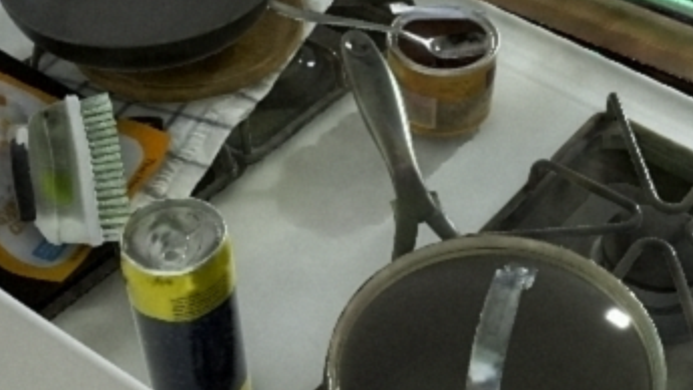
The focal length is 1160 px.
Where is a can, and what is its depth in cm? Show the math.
Position in the image: (195, 314)
Endpoints: (134, 322), (241, 307)
Size in pixels = sqrt((241 - 134)**2 + (322 - 307)**2) = 108 px
Actual size ~ 5.7 cm
Depth = focal length * actual size / size in pixels = 1160 * 5.7 / 108 = 61.2 cm
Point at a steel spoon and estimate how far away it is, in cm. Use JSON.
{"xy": [446, 49], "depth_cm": 88.4}
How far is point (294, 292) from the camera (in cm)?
76.8
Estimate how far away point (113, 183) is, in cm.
73.5
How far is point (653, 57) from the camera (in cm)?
129.2
